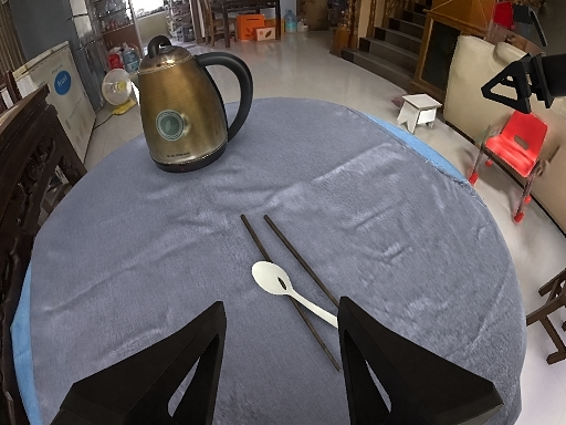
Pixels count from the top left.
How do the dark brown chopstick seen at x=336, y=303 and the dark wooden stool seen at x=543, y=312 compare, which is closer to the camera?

dark brown chopstick

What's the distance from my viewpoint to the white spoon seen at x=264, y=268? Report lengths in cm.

30.7

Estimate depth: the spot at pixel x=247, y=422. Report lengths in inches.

7.8

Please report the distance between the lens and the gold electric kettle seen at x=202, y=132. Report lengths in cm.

39.6

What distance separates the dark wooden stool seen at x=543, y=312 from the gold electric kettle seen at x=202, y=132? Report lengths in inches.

52.9

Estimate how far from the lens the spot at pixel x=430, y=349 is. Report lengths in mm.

238

